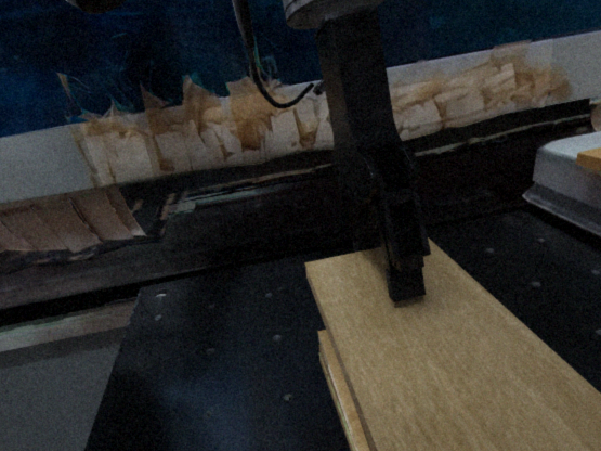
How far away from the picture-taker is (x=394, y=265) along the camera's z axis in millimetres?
198

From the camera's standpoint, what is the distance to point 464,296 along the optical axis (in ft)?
0.70

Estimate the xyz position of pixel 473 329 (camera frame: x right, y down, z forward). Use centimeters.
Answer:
(8.4, 5.1, 19.2)

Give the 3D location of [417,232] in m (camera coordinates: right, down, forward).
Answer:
(0.057, 0.004, 0.193)

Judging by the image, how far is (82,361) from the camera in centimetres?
66.0

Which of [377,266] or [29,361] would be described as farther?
[29,361]

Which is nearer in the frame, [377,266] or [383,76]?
[383,76]

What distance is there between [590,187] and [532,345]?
0.39 m

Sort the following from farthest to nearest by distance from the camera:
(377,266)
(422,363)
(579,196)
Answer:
(579,196) > (377,266) > (422,363)

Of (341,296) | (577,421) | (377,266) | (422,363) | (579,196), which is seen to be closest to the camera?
(577,421)

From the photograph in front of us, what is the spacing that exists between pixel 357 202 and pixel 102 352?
63.9cm

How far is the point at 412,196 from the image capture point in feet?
0.62

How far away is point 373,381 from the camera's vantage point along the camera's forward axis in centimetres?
17.0

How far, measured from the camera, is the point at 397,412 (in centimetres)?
15.5

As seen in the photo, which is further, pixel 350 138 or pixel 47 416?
pixel 47 416

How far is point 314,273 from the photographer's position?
25.2 cm

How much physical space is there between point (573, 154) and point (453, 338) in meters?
0.44

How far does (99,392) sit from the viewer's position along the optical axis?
69.6cm

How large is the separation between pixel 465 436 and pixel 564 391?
0.05 m

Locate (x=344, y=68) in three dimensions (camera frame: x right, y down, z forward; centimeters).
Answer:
(2.2, -7.8, 19.5)

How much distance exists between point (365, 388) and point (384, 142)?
0.390 feet

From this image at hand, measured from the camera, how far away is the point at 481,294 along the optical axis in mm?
214

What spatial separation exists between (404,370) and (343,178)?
0.12 meters
